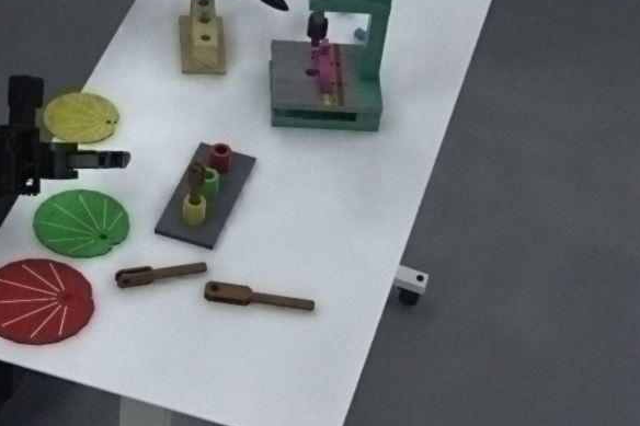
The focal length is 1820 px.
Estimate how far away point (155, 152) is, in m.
2.958
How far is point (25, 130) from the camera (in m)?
2.630
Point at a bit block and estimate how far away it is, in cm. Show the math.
Pixel: (194, 60)
Opposite edges: (179, 36), (223, 34)
Apparent span = sqrt((223 - 179)**2 + (36 - 34)**2) = 44 px
Physical span ~ 7.7 cm
Distance = focal length * physical span / apparent span = 1820 * 7.7 / 44 = 318.5 cm
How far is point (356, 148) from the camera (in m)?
3.013
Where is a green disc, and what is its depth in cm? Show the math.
Pixel: (75, 216)
Opposite edges: (32, 223), (129, 223)
Apparent span = 129 - 32 = 97 px
Physical span ~ 14.8 cm
Distance = focal length * physical span / apparent span = 1820 * 14.8 / 97 = 277.7 cm
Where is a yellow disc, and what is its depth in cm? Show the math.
Pixel: (65, 110)
Opposite edges: (43, 118), (118, 118)
Apparent span = 118 - 43 = 75 px
Physical span ~ 12.2 cm
Distance = focal length * physical span / apparent span = 1820 * 12.2 / 75 = 296.1 cm
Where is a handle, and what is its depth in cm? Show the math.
Pixel: (232, 296)
Opposite edges: (205, 290), (314, 305)
Apparent span = sqrt((314 - 205)**2 + (305 - 290)**2) = 110 px
Physical span ~ 16.6 cm
Distance = focal length * physical span / apparent span = 1820 * 16.6 / 110 = 274.7 cm
